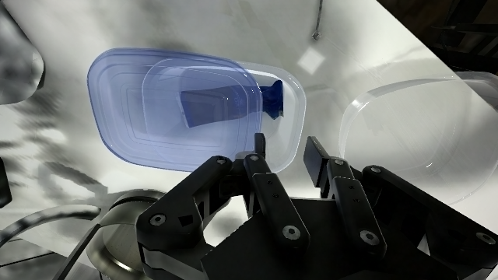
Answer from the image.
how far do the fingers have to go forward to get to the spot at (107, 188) 128 millimetres
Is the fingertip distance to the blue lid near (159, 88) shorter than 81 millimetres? no
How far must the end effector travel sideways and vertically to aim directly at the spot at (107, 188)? left 254 millimetres / down 142 millimetres
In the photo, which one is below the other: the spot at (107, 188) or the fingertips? the spot at (107, 188)
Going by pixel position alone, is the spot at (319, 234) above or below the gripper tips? below
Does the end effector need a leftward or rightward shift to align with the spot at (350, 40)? right
